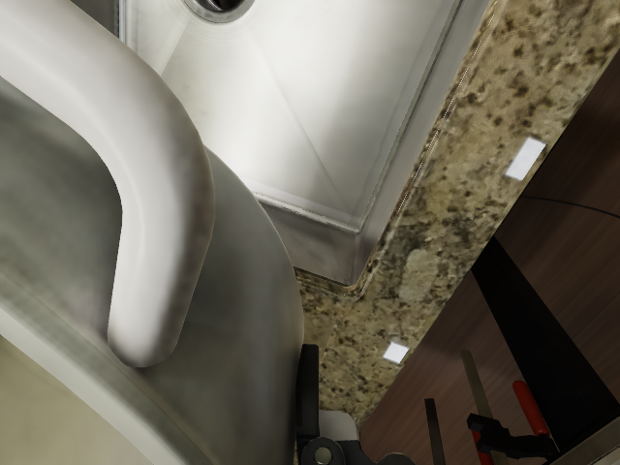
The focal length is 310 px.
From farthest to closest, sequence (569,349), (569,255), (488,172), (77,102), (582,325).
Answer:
(582,325), (569,255), (569,349), (488,172), (77,102)

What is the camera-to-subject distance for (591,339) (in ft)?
4.18

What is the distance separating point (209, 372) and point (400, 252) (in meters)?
0.26

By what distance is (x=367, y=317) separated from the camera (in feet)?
1.11

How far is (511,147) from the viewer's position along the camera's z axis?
239mm

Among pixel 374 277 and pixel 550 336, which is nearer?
pixel 374 277

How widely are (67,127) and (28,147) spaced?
17mm

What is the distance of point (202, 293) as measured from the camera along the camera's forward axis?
0.07 meters

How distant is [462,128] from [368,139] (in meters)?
0.18

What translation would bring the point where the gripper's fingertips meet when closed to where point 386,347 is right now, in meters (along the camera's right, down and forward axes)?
(0.094, 0.078, 0.223)

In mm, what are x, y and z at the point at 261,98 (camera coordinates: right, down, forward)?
(-65, -179, 410)

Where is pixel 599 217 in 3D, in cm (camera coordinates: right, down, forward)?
(100.0, -5.2, 105.9)

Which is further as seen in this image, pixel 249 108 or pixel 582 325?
pixel 582 325

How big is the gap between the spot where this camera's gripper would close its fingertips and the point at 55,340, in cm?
10.2

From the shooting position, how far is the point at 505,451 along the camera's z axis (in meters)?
0.40

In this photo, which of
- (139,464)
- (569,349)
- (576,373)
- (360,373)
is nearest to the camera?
(139,464)

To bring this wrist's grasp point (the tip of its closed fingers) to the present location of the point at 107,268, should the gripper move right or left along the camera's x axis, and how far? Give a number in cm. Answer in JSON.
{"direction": "left", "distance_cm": 2.8}

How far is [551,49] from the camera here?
208 mm

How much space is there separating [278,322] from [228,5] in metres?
0.55

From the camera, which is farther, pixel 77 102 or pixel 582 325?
pixel 582 325

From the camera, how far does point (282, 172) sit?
0.45 m

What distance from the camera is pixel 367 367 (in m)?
0.37

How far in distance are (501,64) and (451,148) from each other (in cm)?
6.3

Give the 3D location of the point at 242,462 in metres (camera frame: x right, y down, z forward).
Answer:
(-0.013, 0.045, 0.060)

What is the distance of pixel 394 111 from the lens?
0.39 meters

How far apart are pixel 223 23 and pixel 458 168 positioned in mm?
335

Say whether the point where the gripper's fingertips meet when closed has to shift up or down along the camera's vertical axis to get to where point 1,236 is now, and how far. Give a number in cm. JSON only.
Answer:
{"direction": "up", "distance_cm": 5.3}
